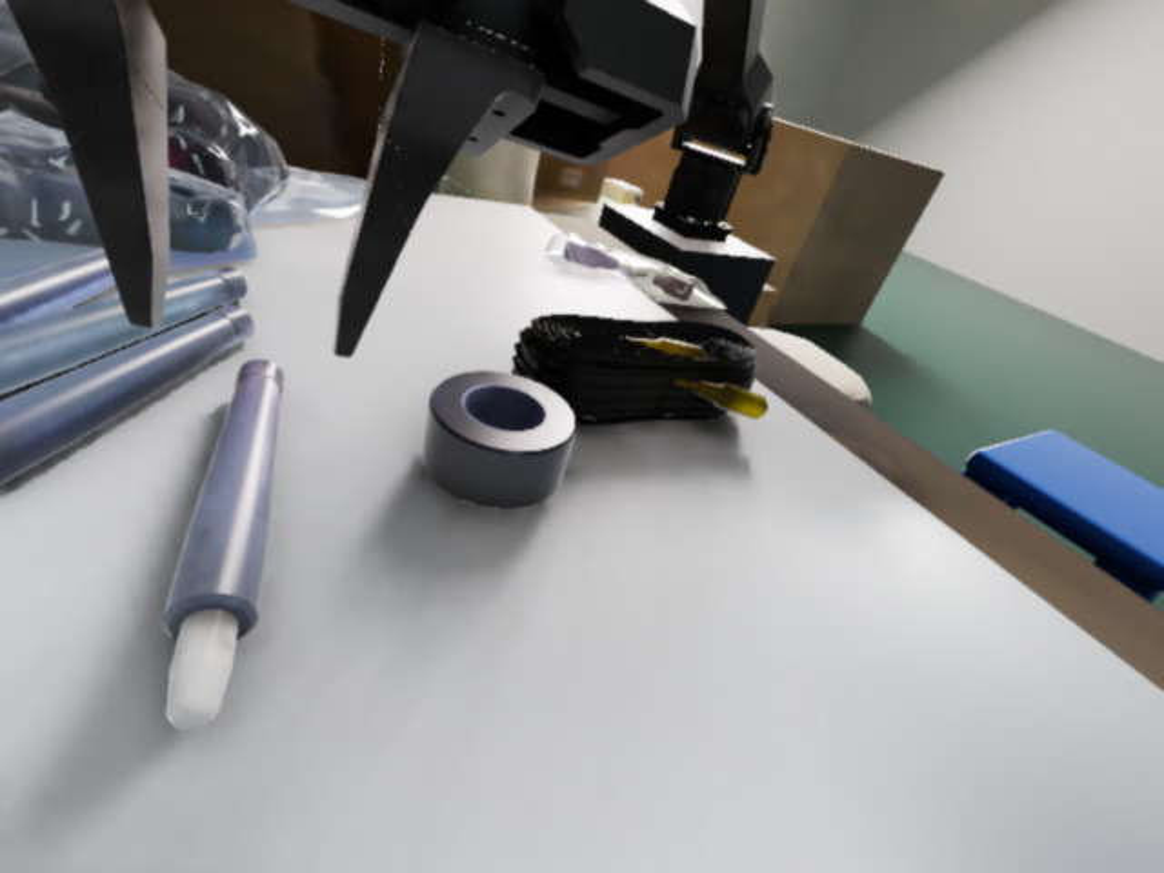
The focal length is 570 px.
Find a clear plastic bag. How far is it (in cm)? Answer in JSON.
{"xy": [335, 193], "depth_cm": 37.9}
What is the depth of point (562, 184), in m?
1.320
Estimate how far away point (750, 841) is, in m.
0.118
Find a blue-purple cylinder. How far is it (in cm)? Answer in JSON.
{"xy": [217, 602], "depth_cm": 11.5}
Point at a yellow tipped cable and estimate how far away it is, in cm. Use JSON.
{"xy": [579, 355], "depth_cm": 21.6}
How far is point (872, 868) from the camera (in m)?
0.120
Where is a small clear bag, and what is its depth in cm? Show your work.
Position in the image: (613, 268)
Opposite edges: (549, 240), (635, 283)
Span in pixels = √((635 - 549)² + (283 - 240)²) = 96 px
Physical span ≈ 6.7 cm
Depth = focal length × physical span / span in pixels = 570 × 6.7 / 96 = 39.8 cm
